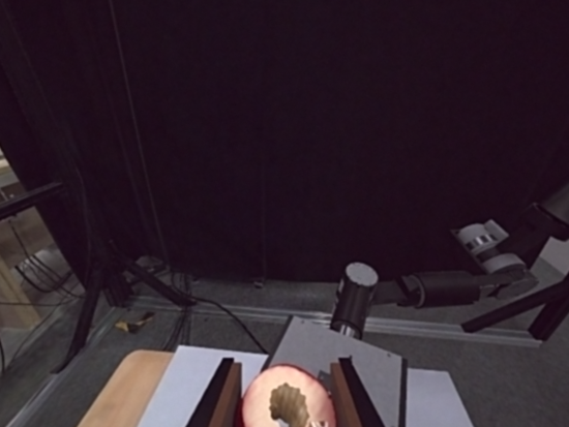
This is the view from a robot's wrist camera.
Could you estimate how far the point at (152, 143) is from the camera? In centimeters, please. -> 113.9
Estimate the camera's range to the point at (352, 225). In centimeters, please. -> 129.8
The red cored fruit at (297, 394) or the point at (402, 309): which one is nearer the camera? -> red cored fruit at (297, 394)
